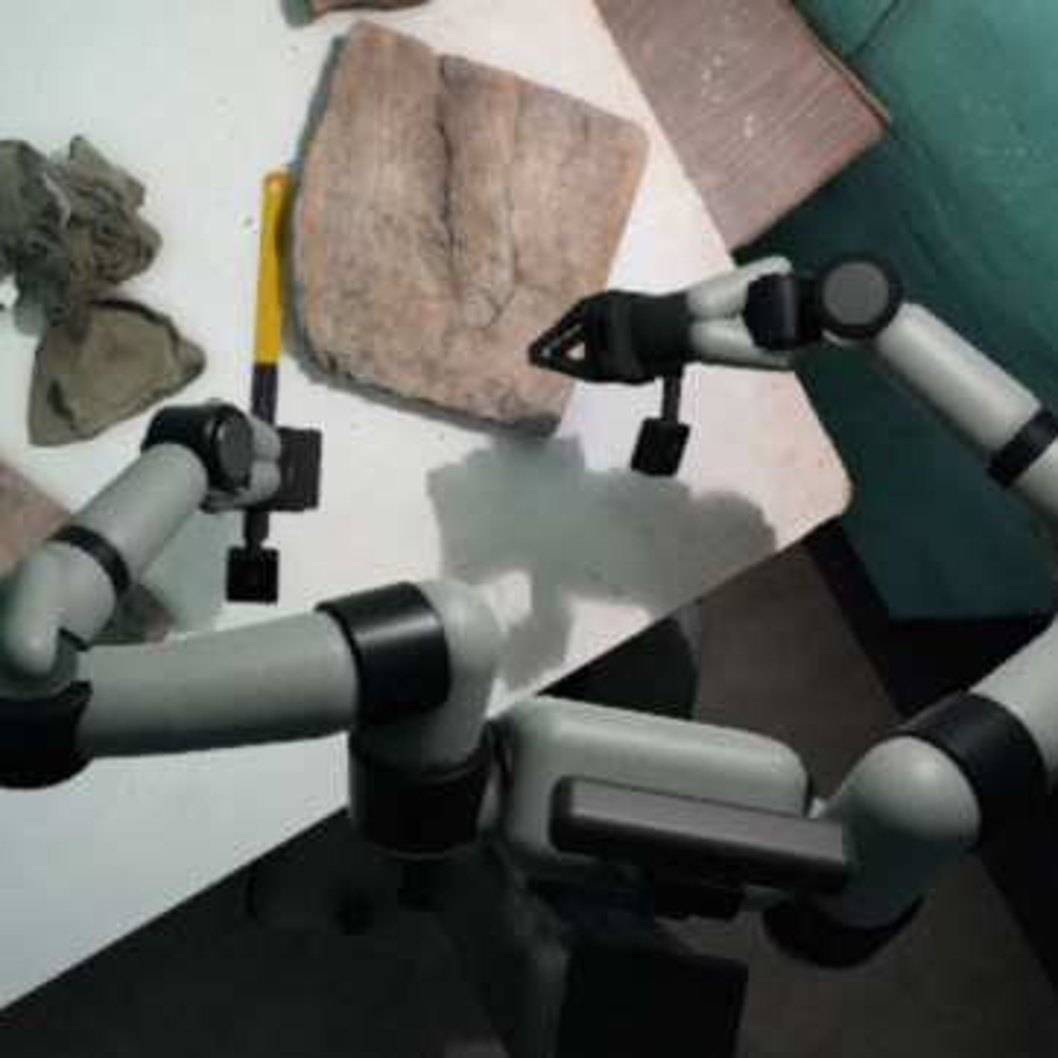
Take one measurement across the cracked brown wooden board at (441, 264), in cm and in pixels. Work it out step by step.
Real span ~ 29.7 cm
Opposite edges: (400, 394), (505, 70)
Span in the image = sqrt((505 - 400)**2 + (394 - 70)**2) = 341 px
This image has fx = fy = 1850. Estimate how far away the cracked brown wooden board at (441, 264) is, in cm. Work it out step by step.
Depth = focal length * real span / span in the image = 1850 * 29.7 / 341 = 161.1 cm
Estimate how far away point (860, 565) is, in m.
2.37
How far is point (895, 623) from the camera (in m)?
2.37
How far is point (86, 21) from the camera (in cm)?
163.2
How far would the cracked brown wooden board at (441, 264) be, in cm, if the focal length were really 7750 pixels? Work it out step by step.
Depth = focal length * real span / span in the image = 7750 * 29.7 / 341 = 675.0 cm
